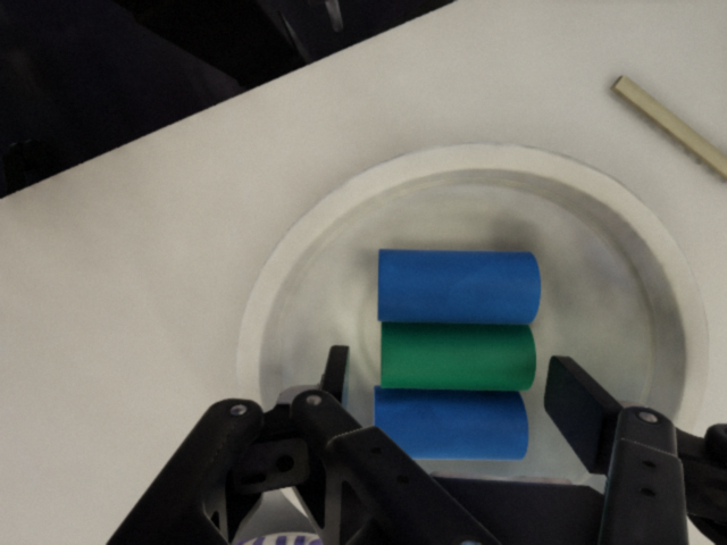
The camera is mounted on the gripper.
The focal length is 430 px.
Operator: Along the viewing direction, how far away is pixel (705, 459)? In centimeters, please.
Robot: ~10.3cm.
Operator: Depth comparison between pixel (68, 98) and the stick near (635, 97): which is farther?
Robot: Pixel (68, 98).
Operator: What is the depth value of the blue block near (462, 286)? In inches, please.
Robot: ~6.2in.
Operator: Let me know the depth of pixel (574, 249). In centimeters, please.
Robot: ~16.7cm.
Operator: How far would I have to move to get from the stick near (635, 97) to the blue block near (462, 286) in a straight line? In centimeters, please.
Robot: ~10.4cm.
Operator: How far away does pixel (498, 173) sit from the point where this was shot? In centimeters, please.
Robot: ~12.8cm.
